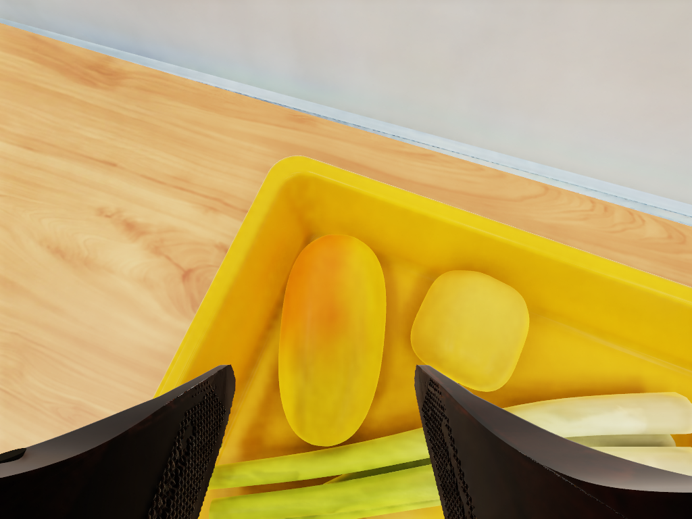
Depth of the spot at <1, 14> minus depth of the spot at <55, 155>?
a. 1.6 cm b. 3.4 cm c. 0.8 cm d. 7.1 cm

d. 7.1 cm

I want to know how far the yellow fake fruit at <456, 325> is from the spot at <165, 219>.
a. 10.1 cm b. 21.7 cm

b. 21.7 cm

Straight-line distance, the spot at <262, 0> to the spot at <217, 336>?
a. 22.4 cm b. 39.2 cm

a. 22.4 cm

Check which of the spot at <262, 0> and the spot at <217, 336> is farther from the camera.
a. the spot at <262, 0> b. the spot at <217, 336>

a. the spot at <262, 0>

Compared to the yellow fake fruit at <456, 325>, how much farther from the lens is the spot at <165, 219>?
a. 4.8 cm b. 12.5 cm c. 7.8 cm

c. 7.8 cm

